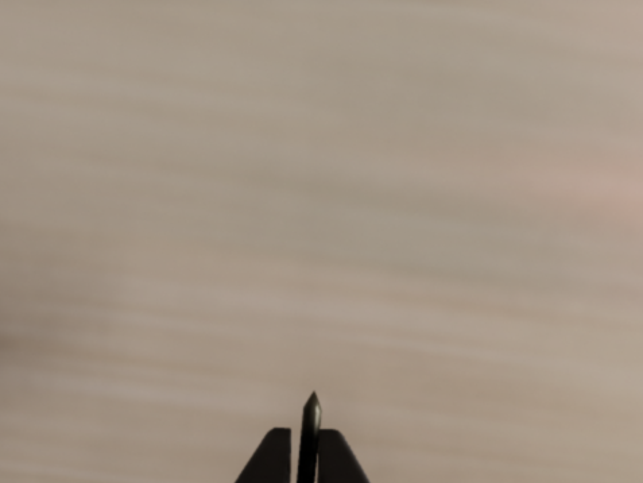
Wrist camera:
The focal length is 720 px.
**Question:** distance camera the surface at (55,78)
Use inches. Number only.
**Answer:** 5

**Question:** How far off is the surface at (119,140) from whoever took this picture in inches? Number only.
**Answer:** 5

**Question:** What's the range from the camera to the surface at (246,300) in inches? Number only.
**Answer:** 6

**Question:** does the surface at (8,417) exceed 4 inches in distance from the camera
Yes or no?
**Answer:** Yes.

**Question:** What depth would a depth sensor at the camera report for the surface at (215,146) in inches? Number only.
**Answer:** 5

